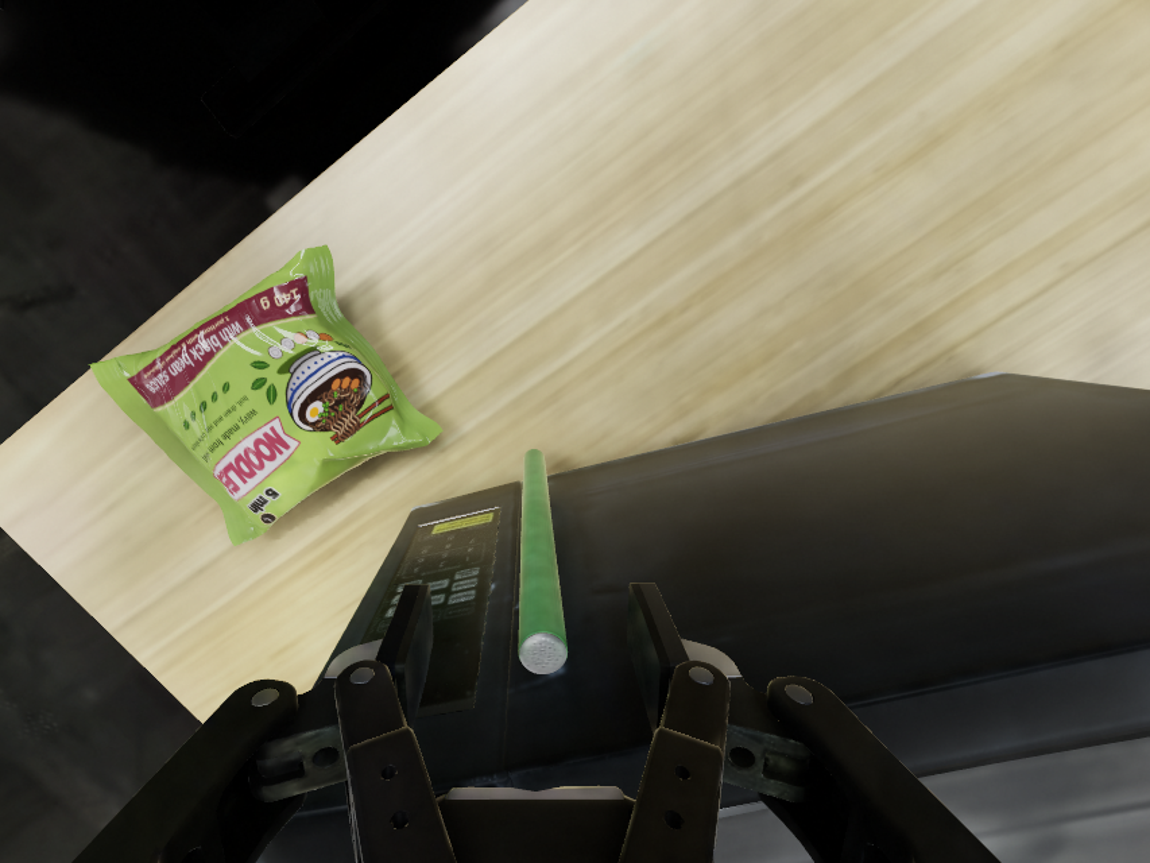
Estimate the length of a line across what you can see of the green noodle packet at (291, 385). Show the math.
Actual span ≈ 16.2 cm
Edge pixels: (167, 454), (370, 343)
Apparent span = √((370 − 167)² + (454 − 343)²) = 231 px
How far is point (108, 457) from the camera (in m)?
0.39
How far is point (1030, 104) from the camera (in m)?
0.33
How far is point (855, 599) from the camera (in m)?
0.17
